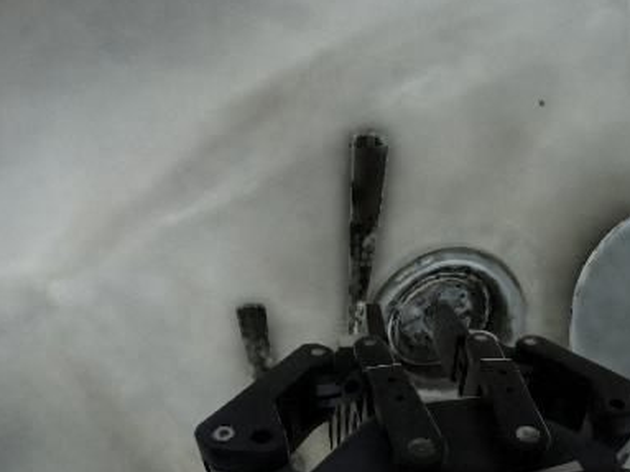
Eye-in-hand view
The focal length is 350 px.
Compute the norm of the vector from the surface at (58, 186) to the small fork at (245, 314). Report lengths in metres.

0.134 m

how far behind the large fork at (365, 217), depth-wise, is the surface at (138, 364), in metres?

0.035 m

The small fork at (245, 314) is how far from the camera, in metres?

0.216 m

